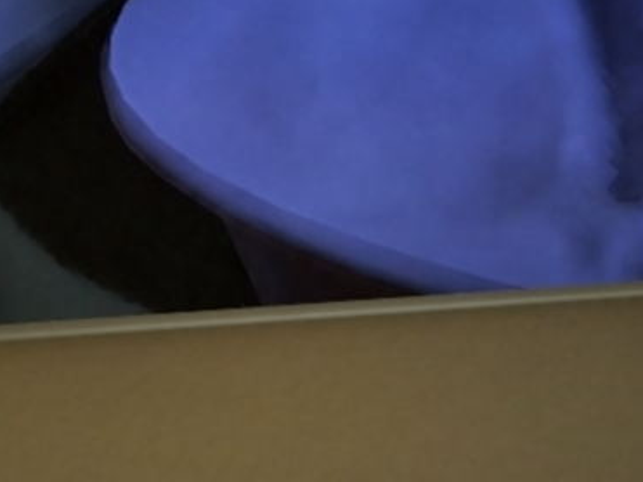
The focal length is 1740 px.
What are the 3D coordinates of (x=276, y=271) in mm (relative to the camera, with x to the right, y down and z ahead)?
(-8, 5, 303)

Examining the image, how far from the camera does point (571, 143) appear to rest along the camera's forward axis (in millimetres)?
254

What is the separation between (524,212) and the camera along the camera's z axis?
248 mm

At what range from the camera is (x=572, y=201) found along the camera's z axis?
248 mm

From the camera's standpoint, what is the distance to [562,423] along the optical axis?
165mm

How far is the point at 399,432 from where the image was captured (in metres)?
0.16

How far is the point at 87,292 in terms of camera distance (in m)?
0.34

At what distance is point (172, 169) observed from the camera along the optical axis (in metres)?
0.26

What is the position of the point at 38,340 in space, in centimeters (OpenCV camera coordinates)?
(-2.7, 0.9, 16.5)

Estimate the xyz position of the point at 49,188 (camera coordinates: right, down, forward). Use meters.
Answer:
(-0.055, -0.011, 0.348)

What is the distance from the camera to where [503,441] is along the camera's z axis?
0.16 meters

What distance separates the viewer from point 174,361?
0.17 m
